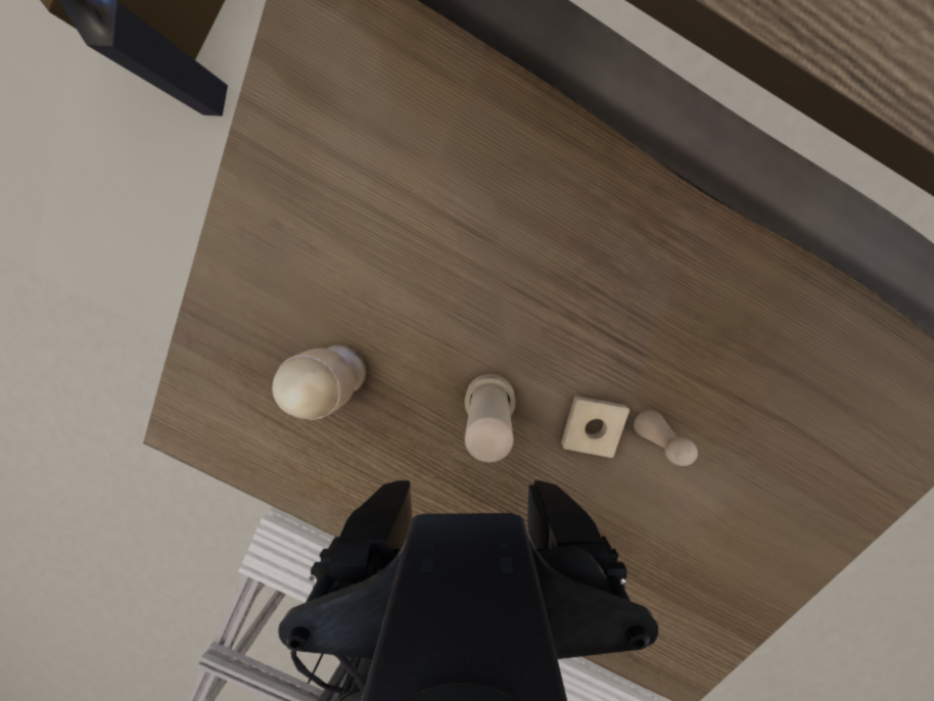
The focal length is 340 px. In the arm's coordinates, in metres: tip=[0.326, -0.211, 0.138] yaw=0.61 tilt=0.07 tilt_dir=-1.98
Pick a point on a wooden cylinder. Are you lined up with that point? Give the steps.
Wooden cylinder: at (481, 436)
Spot straight below the gripper: (475, 449)
Offset right in the picture ≈ 0.004 m
Offset up in the picture ≈ 0.008 m
Picture right, in the arm's axes = (cos(yaw), sin(yaw)) = (cos(0.61), sin(0.61)) = (0.820, 0.573)
Picture up, in the arm's axes = (-sin(yaw), cos(yaw)) = (-0.573, 0.820)
Move = offset right × picture right + offset up × picture up = 0.004 × (0.820, 0.573) + 0.008 × (-0.573, 0.820) = (-0.001, 0.009) m
Target = tip + move = (0.326, -0.211) + (-0.001, 0.009) = (0.325, -0.202) m
Distance to move = √((-0.001)² + 0.009²) = 0.009 m
Lined up (within 0.02 m)? 0.009 < 0.02, so yes
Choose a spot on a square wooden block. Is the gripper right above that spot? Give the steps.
Square wooden block: at (597, 411)
Spot straight below the gripper: (475, 449)
Offset right in the picture ≈ 0.096 m
Offset up in the picture ≈ -0.002 m
Picture right, in the arm's axes = (cos(yaw), sin(yaw)) = (cos(0.61), sin(0.61)) = (0.820, 0.573)
Picture up, in the arm's axes = (-sin(yaw), cos(yaw)) = (-0.573, 0.820)
Move = offset right × picture right + offset up × picture up = 0.096 × (0.820, 0.573) + (-0.002) × (-0.573, 0.820) = (0.080, 0.053) m
Target = tip + move = (0.326, -0.211) + (0.080, 0.053) = (0.406, -0.158) m
Distance to move = √(0.080² + 0.053²) = 0.096 m
Lined up (within 0.02 m)? 0.096 ≥ 0.02, so no
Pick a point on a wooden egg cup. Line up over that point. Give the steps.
Wooden egg cup: at (348, 376)
Spot straight below the gripper: (475, 449)
Offset right in the picture ≈ -0.094 m
Offset up in the picture ≈ 0.033 m
Picture right, in the arm's axes = (cos(yaw), sin(yaw)) = (cos(0.61), sin(0.61)) = (0.820, 0.573)
Picture up, in the arm's axes = (-sin(yaw), cos(yaw)) = (-0.573, 0.820)
Move = offset right × picture right + offset up × picture up = -0.094 × (0.820, 0.573) + 0.033 × (-0.573, 0.820) = (-0.096, -0.027) m
Target = tip + move = (0.326, -0.211) + (-0.096, -0.027) = (0.230, -0.238) m
Distance to move = √((-0.096)² + (-0.027)²) = 0.100 m
Lined up already (within 0.02 m)? 0.100 ≥ 0.02, so no
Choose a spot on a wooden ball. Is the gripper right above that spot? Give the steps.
Wooden ball: at (313, 387)
Spot straight below the gripper: (475, 449)
Offset right in the picture ≈ -0.104 m
Offset up in the picture ≈ 0.033 m
Picture right, in the arm's axes = (cos(yaw), sin(yaw)) = (cos(0.61), sin(0.61)) = (0.820, 0.573)
Picture up, in the arm's axes = (-sin(yaw), cos(yaw)) = (-0.573, 0.820)
Move = offset right × picture right + offset up × picture up = -0.104 × (0.820, 0.573) + 0.033 × (-0.573, 0.820) = (-0.104, -0.033) m
Target = tip + move = (0.326, -0.211) + (-0.104, -0.033) = (0.222, -0.244) m
Distance to move = √((-0.104)² + (-0.033)²) = 0.109 m
Lined up (within 0.02 m)? 0.109 ≥ 0.02, so no
